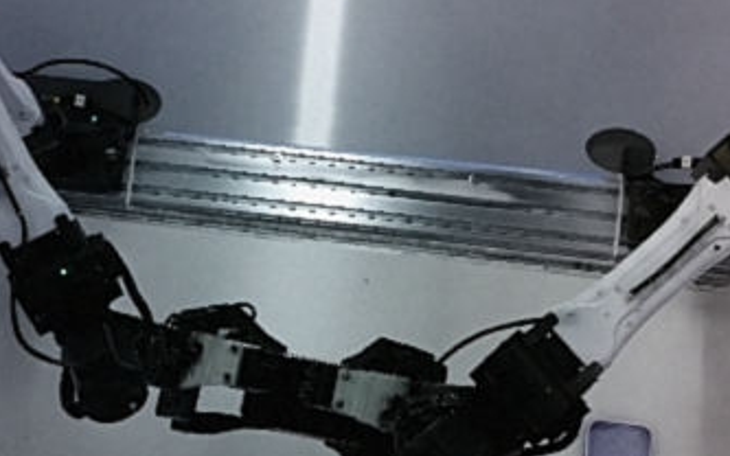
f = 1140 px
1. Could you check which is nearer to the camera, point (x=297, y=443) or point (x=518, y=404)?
Point (x=518, y=404).
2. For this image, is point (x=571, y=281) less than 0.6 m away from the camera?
Nope.
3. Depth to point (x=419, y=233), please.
~1.36 m.
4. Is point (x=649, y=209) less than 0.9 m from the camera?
Nope.
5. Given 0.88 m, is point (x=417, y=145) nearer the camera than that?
Nope.
